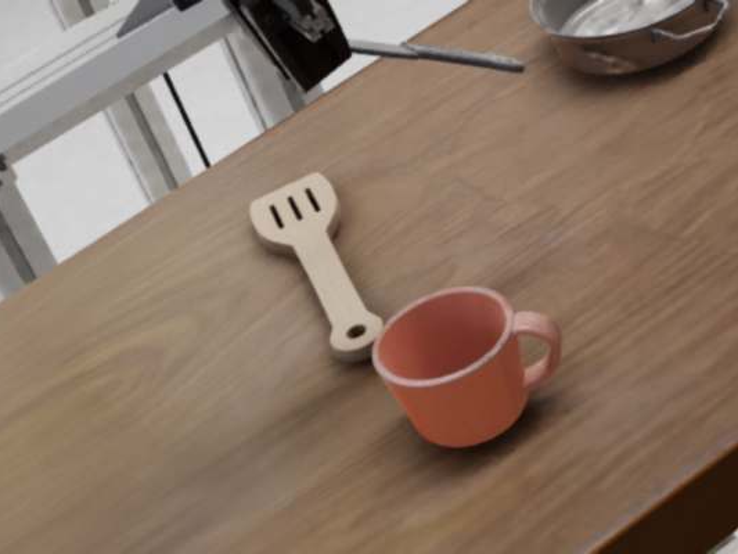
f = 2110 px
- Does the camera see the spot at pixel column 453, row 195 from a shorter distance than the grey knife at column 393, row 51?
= No
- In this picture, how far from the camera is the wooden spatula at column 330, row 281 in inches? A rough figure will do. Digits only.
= 38
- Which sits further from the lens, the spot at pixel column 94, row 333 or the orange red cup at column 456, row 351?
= spot at pixel column 94, row 333
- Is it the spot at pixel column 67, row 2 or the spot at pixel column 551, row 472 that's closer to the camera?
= spot at pixel column 551, row 472
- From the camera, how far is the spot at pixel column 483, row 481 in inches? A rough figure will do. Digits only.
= 33
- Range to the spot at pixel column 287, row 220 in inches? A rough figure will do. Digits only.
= 40
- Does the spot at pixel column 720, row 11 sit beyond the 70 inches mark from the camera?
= No
